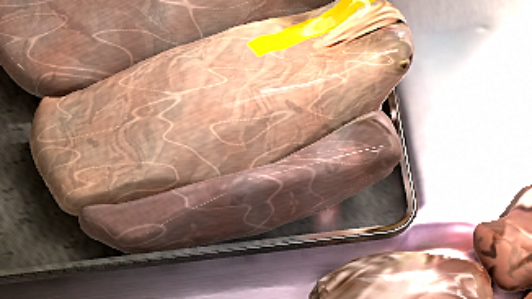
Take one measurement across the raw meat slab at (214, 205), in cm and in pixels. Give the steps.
Actual size ≈ 32.1 cm
Opposite edges: (103, 243), (399, 144)
Size in pixels = sqrt((399 - 103)^2 + (243 - 144)^2) = 312 px
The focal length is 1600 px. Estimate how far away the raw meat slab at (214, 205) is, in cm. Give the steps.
Distance from the camera = focal length * actual size / size in pixels = 1600 * 32.1 / 312 = 164.6 cm
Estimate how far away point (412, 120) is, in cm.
175.9
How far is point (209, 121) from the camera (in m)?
1.632
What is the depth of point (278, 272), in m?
1.688
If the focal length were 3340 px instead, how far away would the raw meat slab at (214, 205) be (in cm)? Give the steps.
Distance from the camera = focal length * actual size / size in pixels = 3340 * 32.1 / 312 = 343.6 cm
